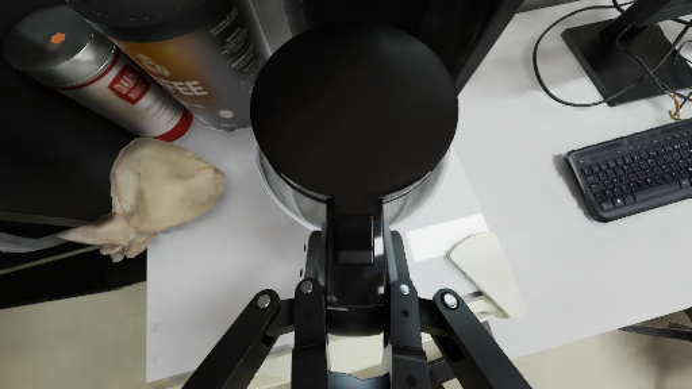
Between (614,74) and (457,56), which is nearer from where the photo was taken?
(457,56)

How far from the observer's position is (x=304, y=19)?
0.192 meters

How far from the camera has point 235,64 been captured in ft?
0.833

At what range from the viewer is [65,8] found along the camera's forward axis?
8.88 inches

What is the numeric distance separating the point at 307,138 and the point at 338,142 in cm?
1.7

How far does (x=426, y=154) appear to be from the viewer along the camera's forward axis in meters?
0.108

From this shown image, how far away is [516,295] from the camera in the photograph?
0.267 meters

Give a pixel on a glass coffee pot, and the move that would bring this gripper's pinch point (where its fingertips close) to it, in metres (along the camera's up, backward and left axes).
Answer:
(348, 158), offset (0.039, 0.026, 0.004)

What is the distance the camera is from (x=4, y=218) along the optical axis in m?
0.202

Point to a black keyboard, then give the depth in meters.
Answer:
(627, 162), 0.439 meters

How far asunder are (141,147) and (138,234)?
0.367ft

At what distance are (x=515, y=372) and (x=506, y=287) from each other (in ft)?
0.826

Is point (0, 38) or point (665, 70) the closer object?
point (0, 38)

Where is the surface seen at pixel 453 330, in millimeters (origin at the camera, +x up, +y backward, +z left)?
(-53, -82, -42)

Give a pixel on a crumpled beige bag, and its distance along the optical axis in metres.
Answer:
[162, 173], 0.264 metres

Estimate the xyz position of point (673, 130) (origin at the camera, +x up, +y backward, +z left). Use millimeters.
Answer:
(139, -454, -710)

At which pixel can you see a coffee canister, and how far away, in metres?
(210, 80), 0.252 metres

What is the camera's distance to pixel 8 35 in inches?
8.48

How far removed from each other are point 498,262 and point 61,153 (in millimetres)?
549

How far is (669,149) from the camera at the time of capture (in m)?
0.443

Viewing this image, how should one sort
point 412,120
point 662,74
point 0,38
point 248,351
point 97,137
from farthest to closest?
point 662,74 > point 97,137 > point 0,38 > point 412,120 > point 248,351
